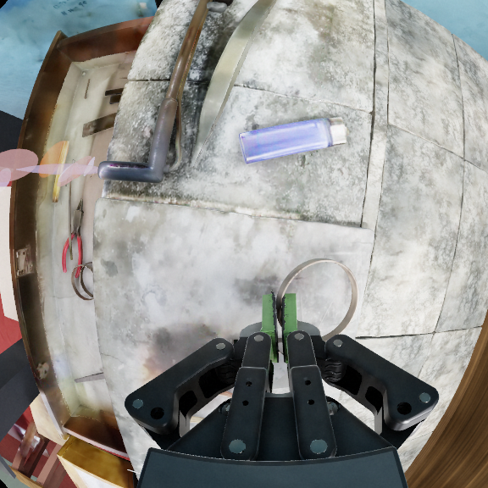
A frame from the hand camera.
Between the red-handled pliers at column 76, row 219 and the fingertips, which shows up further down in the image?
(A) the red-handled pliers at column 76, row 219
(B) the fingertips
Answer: (B) the fingertips
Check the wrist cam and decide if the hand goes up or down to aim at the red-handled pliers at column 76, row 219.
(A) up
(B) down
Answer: (A) up
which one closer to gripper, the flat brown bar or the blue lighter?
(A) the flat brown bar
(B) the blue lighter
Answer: (B) the blue lighter
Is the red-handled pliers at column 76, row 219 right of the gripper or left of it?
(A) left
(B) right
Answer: (A) left
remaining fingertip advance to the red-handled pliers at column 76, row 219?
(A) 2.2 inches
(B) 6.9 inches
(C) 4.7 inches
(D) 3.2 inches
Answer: (B) 6.9 inches
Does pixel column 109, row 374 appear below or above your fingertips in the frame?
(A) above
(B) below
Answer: (B) below
